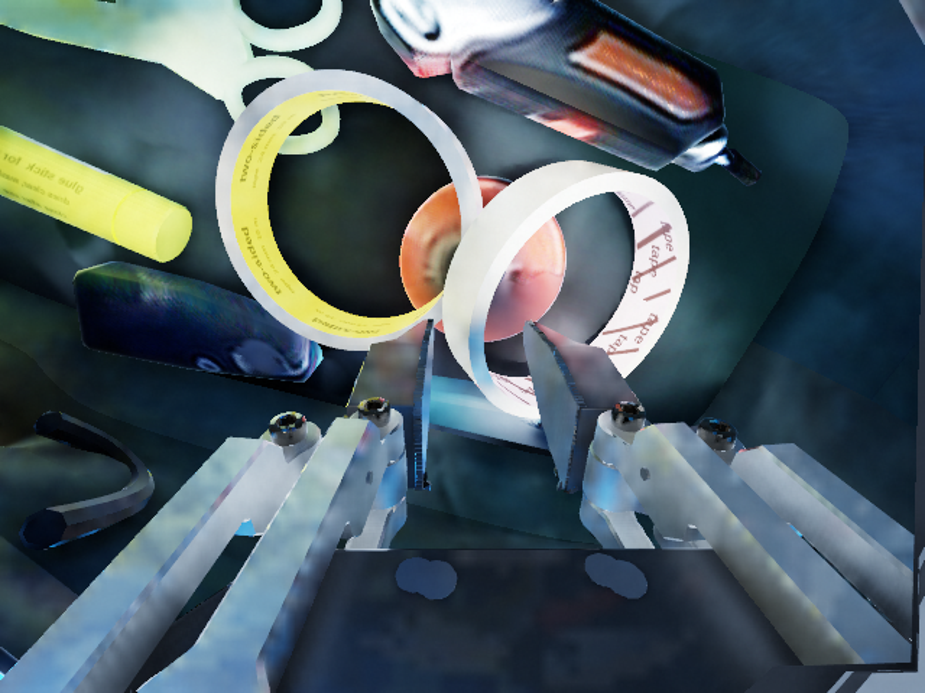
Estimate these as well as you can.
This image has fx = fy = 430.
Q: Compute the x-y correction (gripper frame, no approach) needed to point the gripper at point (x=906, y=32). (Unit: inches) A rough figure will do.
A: right 5, then up 3
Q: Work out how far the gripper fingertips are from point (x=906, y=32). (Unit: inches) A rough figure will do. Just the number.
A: 6
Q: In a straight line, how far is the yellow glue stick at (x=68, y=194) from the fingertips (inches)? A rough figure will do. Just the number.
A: 6
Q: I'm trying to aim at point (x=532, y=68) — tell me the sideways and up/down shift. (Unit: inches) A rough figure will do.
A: right 1, then up 3
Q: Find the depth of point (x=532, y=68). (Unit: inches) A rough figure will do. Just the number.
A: 5
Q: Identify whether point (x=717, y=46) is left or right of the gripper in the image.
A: right
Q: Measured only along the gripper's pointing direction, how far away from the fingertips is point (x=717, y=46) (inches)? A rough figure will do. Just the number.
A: 2
